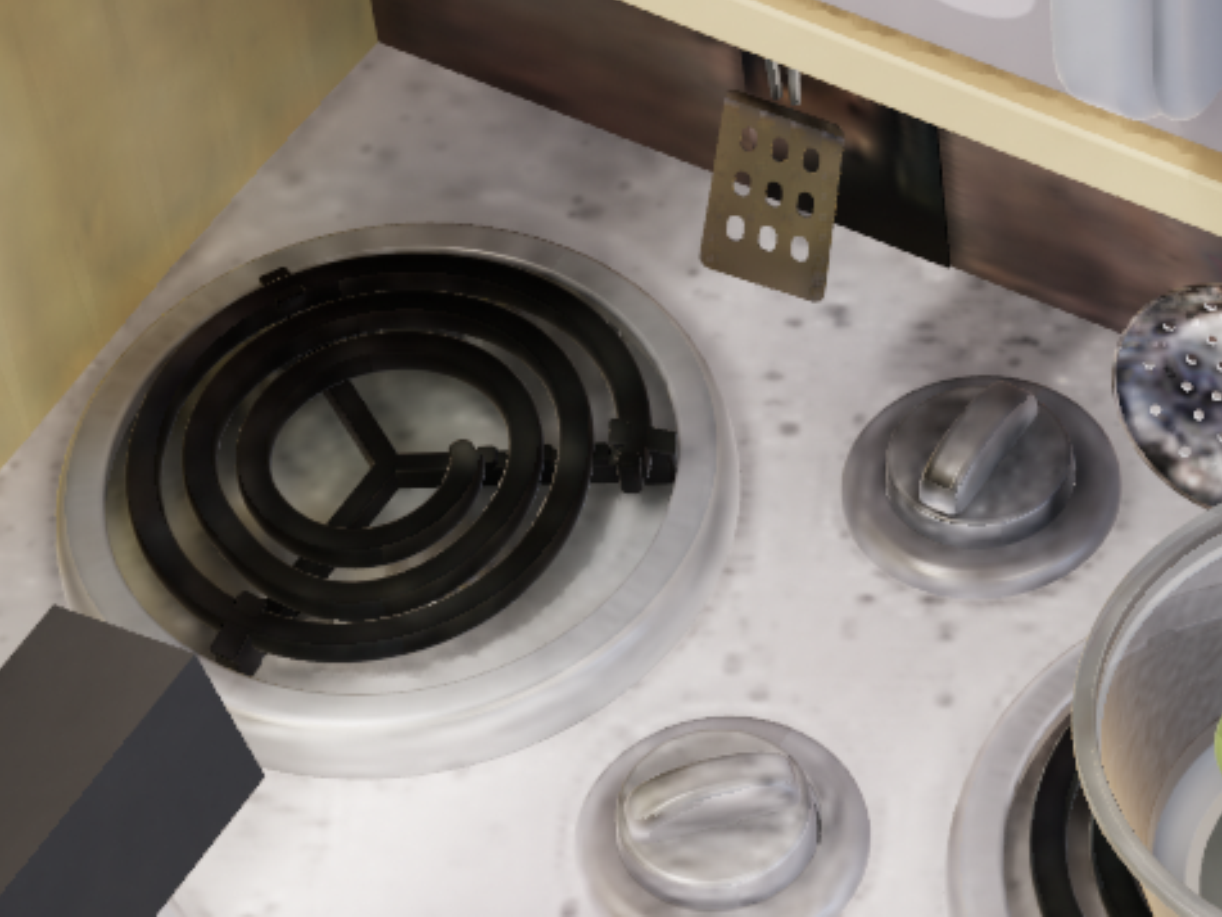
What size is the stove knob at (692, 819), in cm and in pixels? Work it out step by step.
Physical size ≈ 3.7 cm
Edge pixels: (616, 819), (816, 819)
Size in pixels = 816 − 616 = 200 px
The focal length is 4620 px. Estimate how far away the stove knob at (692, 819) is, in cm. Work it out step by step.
Distance from the camera = focal length × physical size / size in pixels = 4620 × 3.7 / 200 = 85.5 cm
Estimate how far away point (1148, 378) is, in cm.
82.9
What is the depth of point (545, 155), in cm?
97.7
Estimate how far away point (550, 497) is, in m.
0.89
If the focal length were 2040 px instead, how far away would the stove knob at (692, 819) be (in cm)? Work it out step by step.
Distance from the camera = focal length × physical size / size in pixels = 2040 × 3.7 / 200 = 37.7 cm
